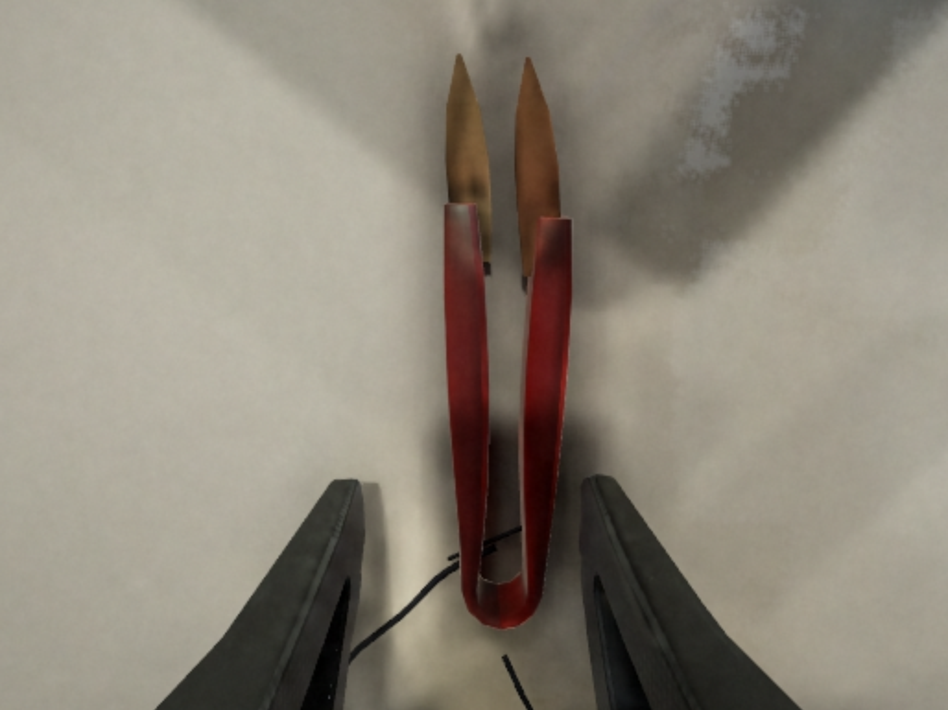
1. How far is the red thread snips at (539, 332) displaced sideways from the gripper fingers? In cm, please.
For the red thread snips at (539, 332): 1.2 centimetres right.
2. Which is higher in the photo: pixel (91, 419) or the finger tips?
In the photo, pixel (91, 419) appears higher than the finger tips.
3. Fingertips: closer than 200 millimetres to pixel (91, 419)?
Yes
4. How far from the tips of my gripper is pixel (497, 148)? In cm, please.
The fingertips are 6.5 centimetres from pixel (497, 148).
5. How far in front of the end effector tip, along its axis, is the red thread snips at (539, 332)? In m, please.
0.014 metres in the pointing direction.
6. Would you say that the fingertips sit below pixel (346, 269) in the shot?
Yes.
